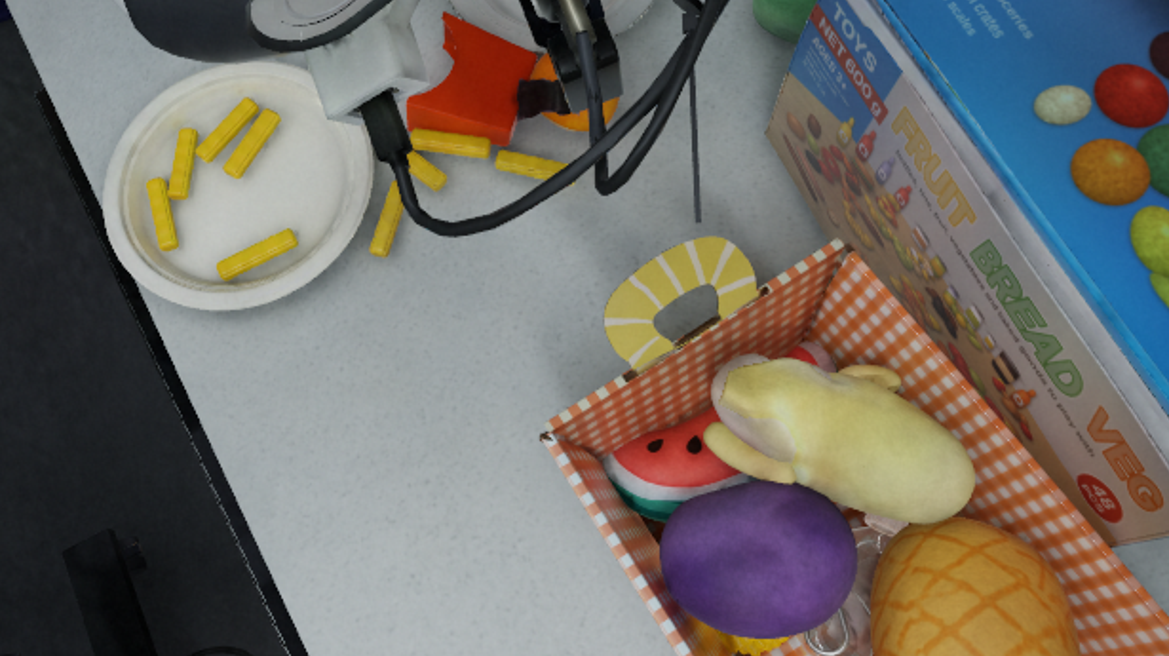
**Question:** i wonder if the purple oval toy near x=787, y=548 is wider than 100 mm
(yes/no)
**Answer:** no

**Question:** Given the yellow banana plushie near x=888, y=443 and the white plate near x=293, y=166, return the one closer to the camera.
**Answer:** the yellow banana plushie

